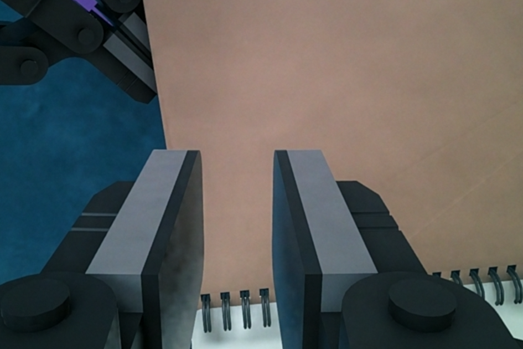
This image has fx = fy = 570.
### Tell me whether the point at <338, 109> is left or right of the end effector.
I'm going with right.

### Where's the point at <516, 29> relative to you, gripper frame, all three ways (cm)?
Head 9.2 cm right, 1.3 cm up and 11.7 cm forward.

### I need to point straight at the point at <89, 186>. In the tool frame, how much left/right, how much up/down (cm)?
The alignment correction needed for the point at <89, 186> in the gripper frame is 7.5 cm left and 7.0 cm down.

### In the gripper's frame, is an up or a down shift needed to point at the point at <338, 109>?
In the gripper's frame, pointing straight at the point at <338, 109> requires the gripper to move down.

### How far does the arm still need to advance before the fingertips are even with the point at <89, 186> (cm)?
Still 17.9 cm.

